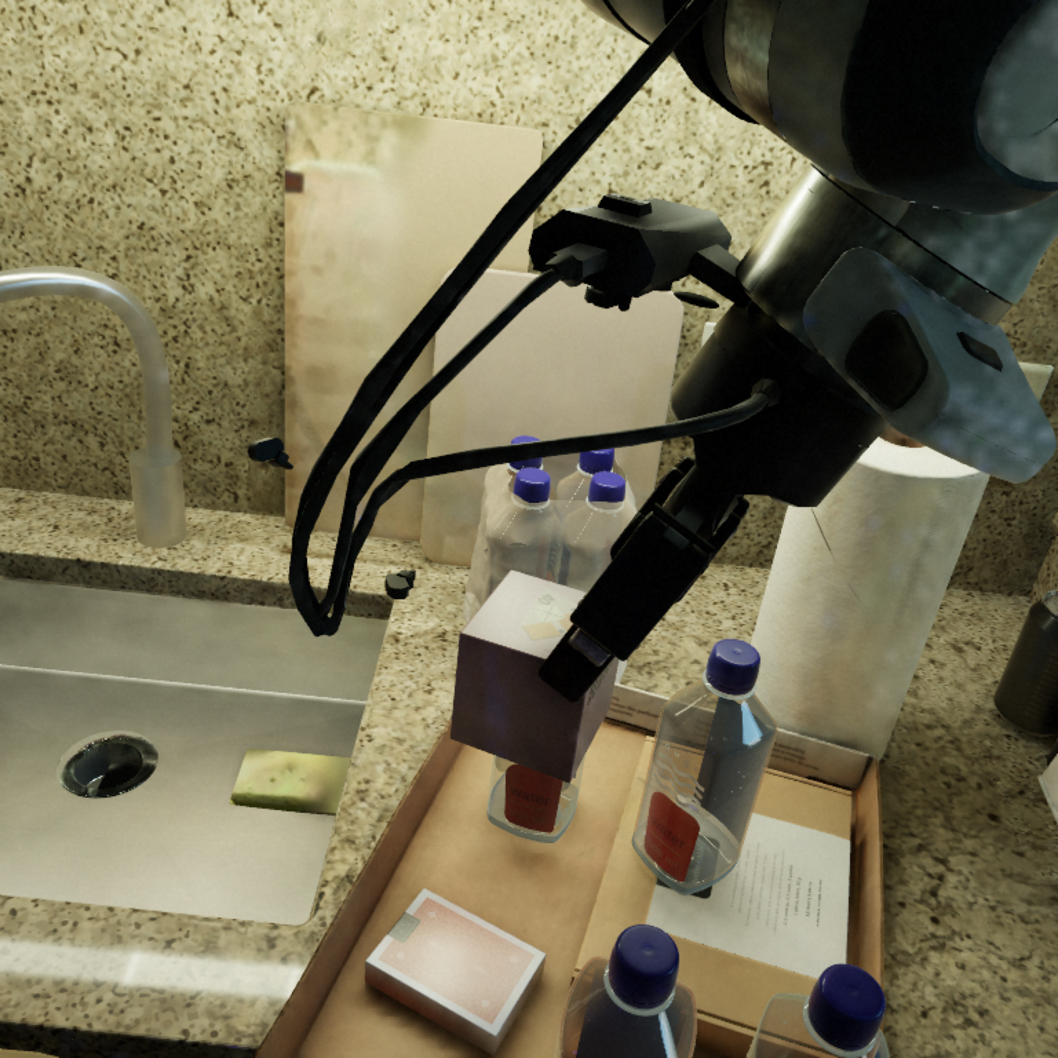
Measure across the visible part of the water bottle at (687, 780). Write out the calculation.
True size: about 7.2 cm
Edge pixels: (647, 769), (756, 799)
Size in the image = sqrt((756 - 647)^2 + (799 - 769)^2) = 113 px
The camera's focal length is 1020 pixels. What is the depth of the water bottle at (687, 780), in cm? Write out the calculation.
Distance from the camera = focal length * true size / size in the image = 1020 * 7.2 / 113 = 65.0 cm
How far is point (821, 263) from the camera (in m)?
0.339
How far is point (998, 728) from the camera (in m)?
0.911
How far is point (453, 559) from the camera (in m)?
1.039
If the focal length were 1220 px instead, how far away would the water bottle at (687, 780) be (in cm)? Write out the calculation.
Distance from the camera = focal length * true size / size in the image = 1220 * 7.2 / 113 = 77.7 cm
